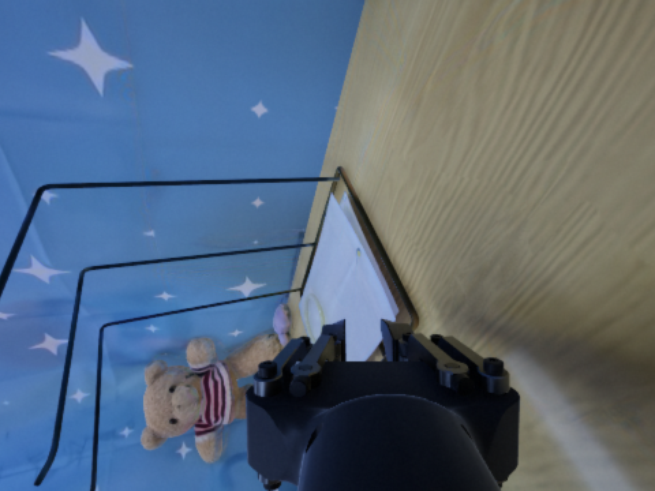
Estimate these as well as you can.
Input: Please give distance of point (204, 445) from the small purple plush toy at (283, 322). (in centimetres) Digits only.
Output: 30.9
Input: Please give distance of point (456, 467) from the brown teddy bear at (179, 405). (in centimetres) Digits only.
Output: 71.2
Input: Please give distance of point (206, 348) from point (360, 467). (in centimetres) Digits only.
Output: 70.8
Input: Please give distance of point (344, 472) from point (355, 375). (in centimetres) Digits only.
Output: 6.2
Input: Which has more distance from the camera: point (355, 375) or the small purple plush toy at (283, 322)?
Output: small purple plush toy at (283, 322)
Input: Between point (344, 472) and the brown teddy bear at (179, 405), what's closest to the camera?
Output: point (344, 472)
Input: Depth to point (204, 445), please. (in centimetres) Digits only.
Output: 69.7
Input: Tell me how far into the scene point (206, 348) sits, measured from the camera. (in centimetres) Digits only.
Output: 70.4
